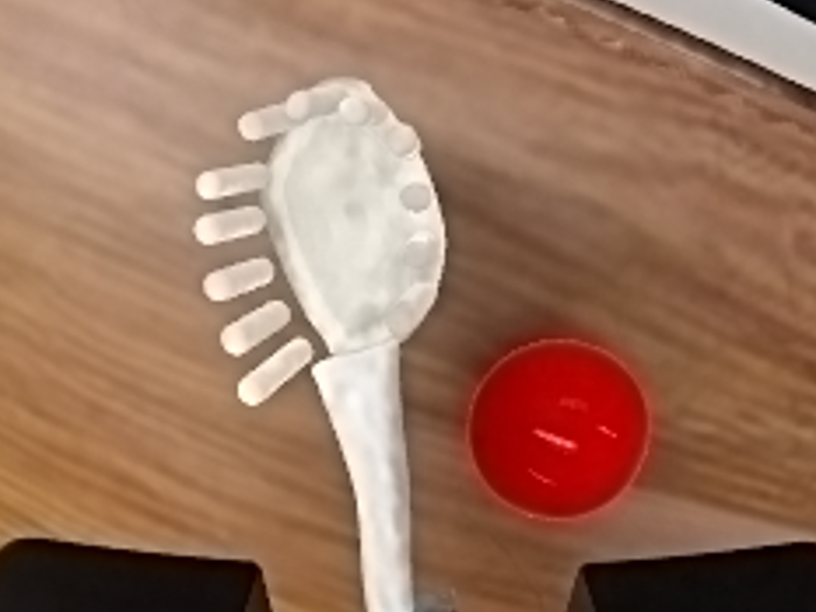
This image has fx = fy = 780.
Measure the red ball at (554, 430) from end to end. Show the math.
Physical size ≈ 4.2 cm
Endpoints: (469, 430), (647, 430)
Apparent size = 647 - 469 = 178 px
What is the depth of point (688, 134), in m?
0.209
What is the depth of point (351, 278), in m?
0.137
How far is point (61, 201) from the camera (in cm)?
21.0
